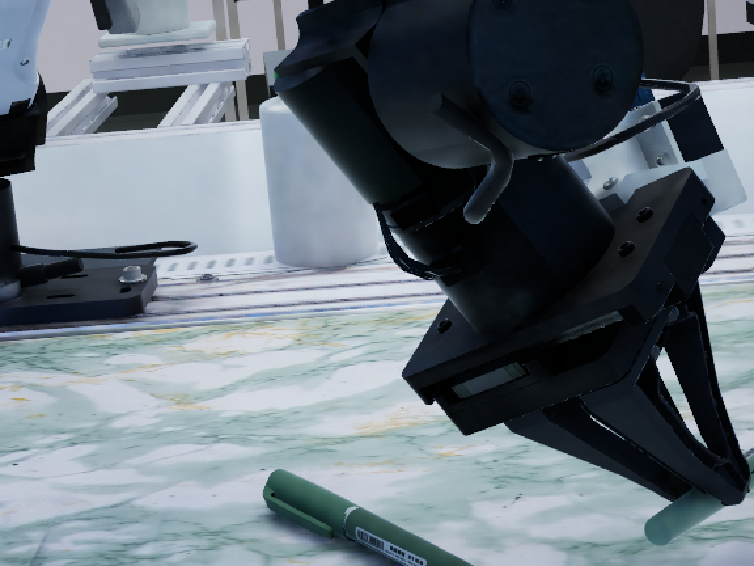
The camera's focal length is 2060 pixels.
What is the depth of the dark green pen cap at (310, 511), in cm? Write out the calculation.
Actual size ≈ 1.7 cm
Edge pixels: (303, 527), (323, 487)
Apparent size = √((323 − 303)² + (527 − 487)²) = 45 px
Distance from the camera = focal length × actual size / apparent size = 2060 × 1.7 / 45 = 77.8 cm
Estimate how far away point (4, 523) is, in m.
0.809
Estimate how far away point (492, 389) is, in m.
0.664
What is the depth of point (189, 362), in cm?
99.9
